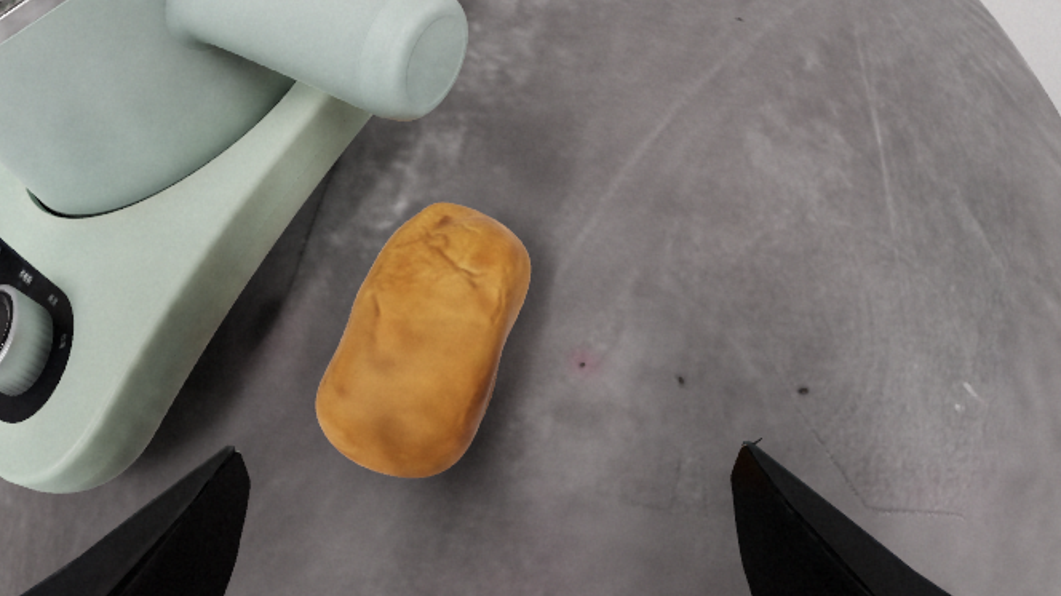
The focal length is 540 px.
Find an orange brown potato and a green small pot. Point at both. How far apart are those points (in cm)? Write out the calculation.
Orange brown potato: pixel (392, 408), depth ~ 13.2 cm
Green small pot: pixel (216, 40), depth ~ 11.6 cm
Difference in the image plane ~ 10.7 cm
Depth difference = 13.2 - 11.6 = 1.6 cm
Distance = sqrt(difference in the image plane**2 + depth difference**2) = sqrt(10.7**2 + 1.6**2) = 10.8 cm
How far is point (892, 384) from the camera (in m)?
0.181
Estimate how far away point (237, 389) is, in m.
0.189
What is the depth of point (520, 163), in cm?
22.8
